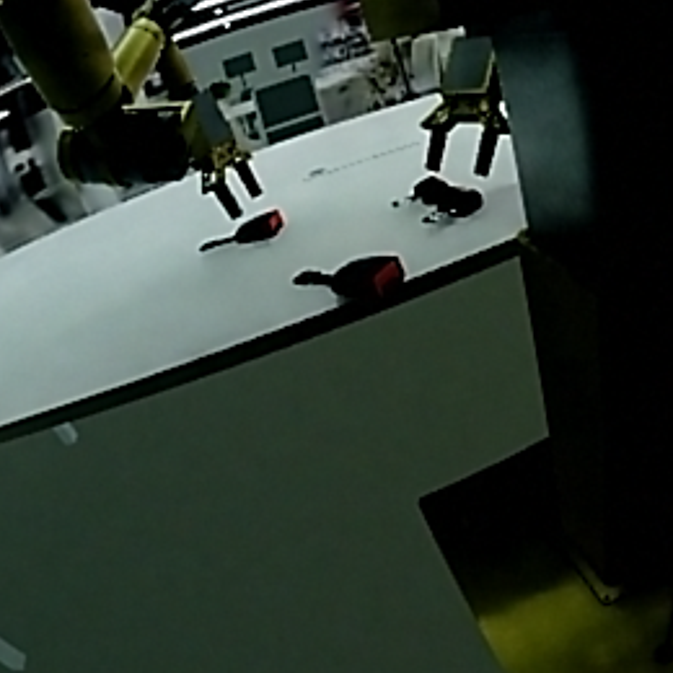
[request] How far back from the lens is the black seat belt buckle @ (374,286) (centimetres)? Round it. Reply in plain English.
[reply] Close to 49 cm.
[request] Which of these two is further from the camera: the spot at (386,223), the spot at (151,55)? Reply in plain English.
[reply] The spot at (386,223), it's more distant.
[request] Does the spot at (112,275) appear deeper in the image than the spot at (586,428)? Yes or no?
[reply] Yes
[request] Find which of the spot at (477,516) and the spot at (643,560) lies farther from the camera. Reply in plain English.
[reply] I'd go with the spot at (477,516).
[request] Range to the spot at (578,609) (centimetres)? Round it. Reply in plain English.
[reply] It's 57 cm away.
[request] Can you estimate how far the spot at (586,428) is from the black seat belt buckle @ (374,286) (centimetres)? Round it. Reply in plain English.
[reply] 25 cm
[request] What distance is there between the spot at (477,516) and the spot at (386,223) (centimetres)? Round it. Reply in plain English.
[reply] I'd say 50 cm.
